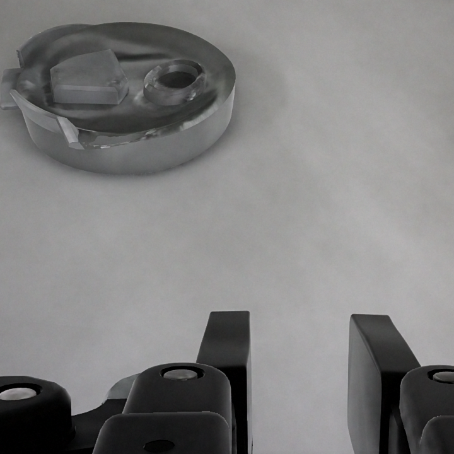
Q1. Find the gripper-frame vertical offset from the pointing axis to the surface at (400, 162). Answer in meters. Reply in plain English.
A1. In the gripper's own frame, the vertical correction needed to align with the surface at (400, 162) is 0.028 meters up.

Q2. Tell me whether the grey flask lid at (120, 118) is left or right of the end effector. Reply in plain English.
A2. For alignment with the grey flask lid at (120, 118), the direction of travel is left.

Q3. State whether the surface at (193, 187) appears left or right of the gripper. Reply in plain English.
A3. For alignment with the surface at (193, 187), the direction of travel is left.

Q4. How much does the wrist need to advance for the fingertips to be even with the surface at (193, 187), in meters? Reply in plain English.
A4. Ignoring sideways offset, the surface at (193, 187) is ahead of the fingertips along the approach axis by 0.147 meters.

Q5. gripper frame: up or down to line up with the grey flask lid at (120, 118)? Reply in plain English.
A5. In the gripper frame, pointing straight at the grey flask lid at (120, 118) requires the gripper to move up.

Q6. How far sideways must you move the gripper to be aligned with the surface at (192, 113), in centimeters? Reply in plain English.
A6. The lateral offset of the surface at (192, 113) from the gripper fingertips is 3.5 centimeters to the left.

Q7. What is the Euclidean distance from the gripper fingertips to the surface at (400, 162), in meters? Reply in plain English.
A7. The gap from the gripper tips to the surface at (400, 162) is around 0.168 meters.

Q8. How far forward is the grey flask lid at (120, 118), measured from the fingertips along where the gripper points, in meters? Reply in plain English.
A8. The forward offset of the grey flask lid at (120, 118) from the gripper's fingertips along the gripper's axis is 0.158 meters.

